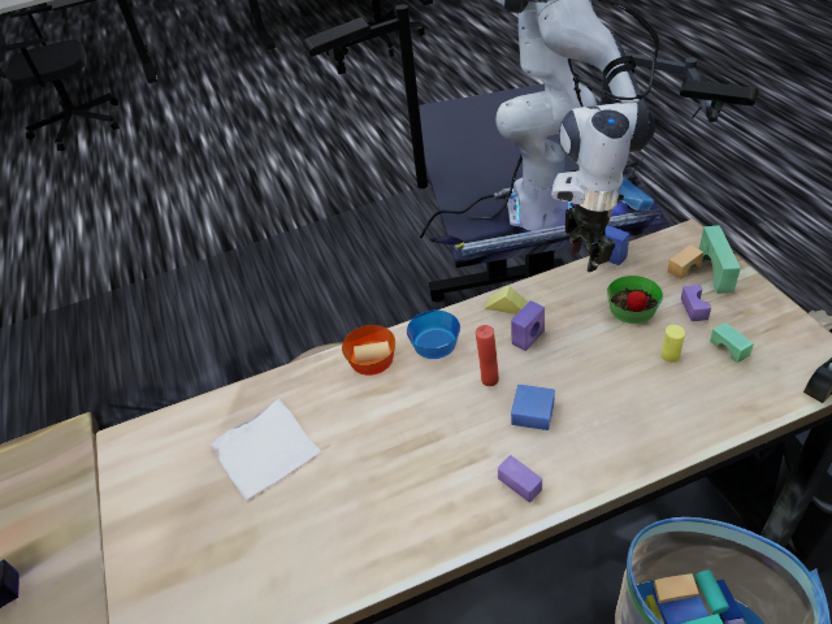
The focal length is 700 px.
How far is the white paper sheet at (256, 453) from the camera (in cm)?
135.2
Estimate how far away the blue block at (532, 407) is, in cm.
140.0
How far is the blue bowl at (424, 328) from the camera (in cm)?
159.2
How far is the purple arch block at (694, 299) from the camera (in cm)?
161.4
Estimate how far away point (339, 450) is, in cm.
138.8
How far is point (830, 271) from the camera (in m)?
2.94
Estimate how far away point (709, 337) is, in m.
1.49
